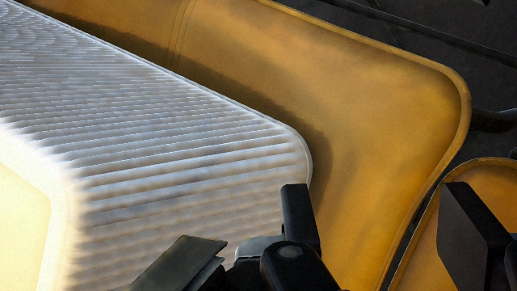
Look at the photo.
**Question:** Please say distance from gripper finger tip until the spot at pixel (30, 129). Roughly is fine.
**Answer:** Approximately 6 inches.

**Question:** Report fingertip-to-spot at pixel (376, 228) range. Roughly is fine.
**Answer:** Approximately 6 inches.

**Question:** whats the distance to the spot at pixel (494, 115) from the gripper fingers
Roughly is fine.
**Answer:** Approximately 9 inches.

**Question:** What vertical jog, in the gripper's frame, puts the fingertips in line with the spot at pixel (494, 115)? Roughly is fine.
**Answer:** 1 inch down.

